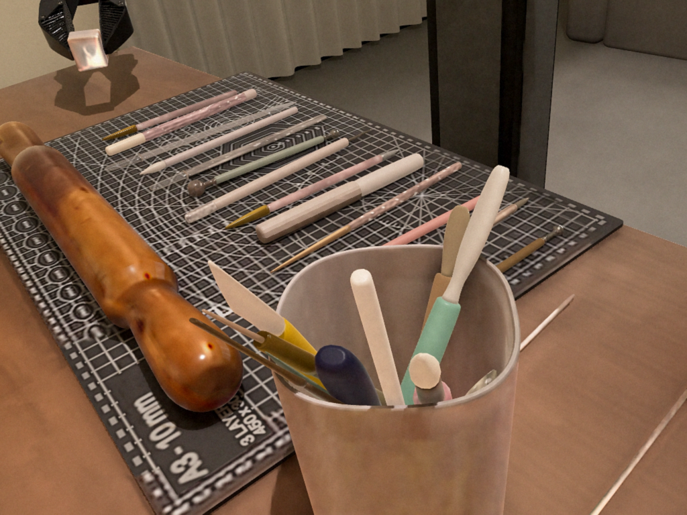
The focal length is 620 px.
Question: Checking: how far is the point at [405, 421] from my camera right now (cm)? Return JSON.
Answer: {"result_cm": 16.2}

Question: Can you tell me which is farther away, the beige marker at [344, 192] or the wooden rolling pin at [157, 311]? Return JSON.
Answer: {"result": "beige marker"}

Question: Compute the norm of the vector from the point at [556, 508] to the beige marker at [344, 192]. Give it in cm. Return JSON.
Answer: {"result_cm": 24.4}

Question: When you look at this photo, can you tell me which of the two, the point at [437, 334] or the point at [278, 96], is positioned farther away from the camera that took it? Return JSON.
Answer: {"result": "point at [278, 96]"}

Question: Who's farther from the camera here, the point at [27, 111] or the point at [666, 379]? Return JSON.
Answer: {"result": "point at [27, 111]"}

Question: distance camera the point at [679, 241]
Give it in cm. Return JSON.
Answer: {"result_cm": 155.1}

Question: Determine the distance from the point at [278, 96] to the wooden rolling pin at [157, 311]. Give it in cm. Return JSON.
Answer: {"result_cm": 36.4}

